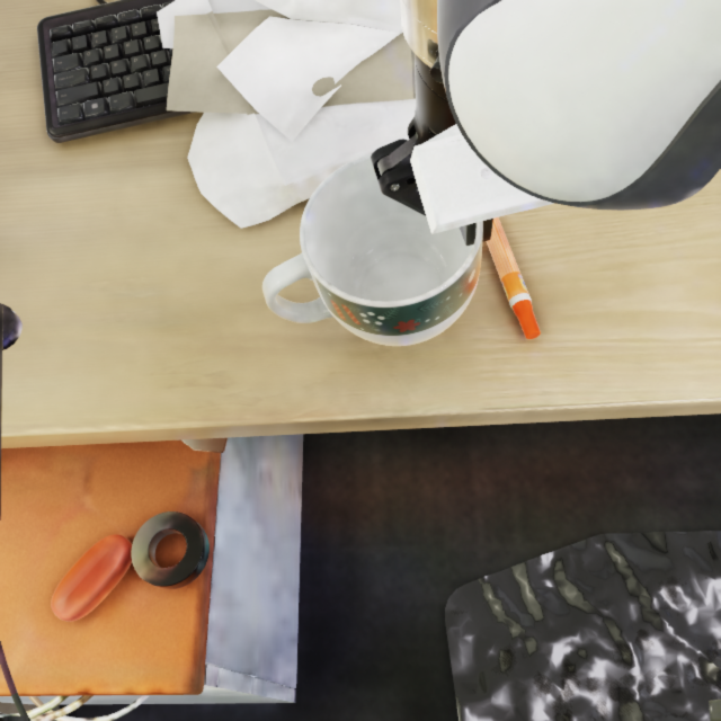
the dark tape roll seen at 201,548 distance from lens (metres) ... 0.704
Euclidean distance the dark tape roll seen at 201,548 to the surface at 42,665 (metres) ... 0.168
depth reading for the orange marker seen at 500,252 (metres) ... 0.625
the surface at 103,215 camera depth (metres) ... 0.696
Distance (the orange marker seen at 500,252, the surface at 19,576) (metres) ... 0.513
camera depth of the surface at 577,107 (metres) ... 0.212
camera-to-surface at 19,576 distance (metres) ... 0.728
